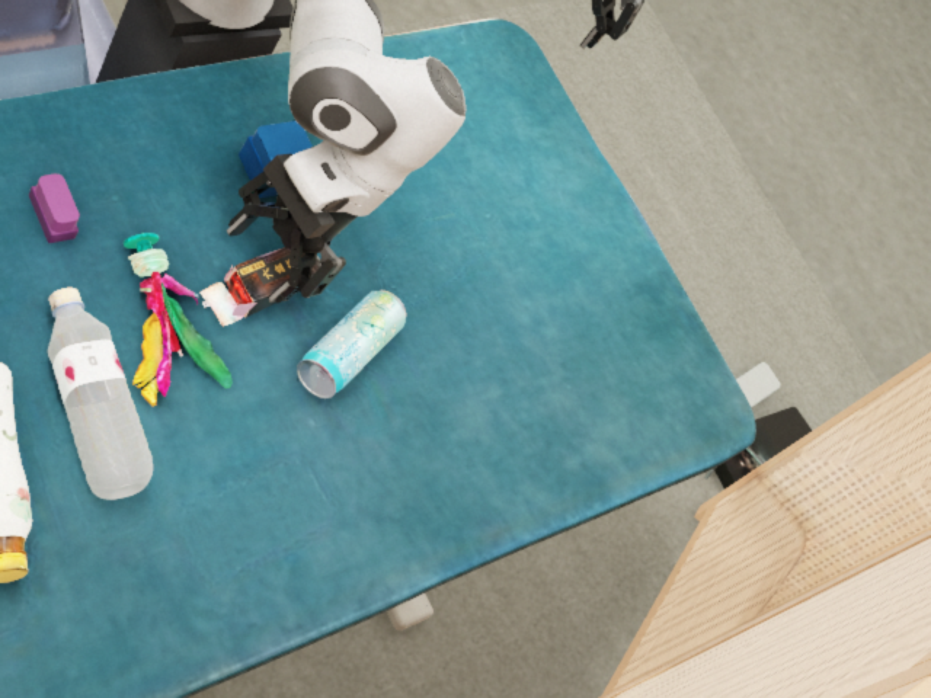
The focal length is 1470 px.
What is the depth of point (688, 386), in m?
1.95
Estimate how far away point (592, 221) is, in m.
2.01
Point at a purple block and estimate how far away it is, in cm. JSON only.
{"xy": [61, 218], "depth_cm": 160.3}
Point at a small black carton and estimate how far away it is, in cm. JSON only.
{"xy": [258, 268], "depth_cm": 168.8}
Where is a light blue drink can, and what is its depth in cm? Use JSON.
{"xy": [377, 325], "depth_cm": 170.0}
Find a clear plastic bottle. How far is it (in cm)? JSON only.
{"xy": [88, 394], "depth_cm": 149.8}
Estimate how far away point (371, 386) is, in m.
1.73
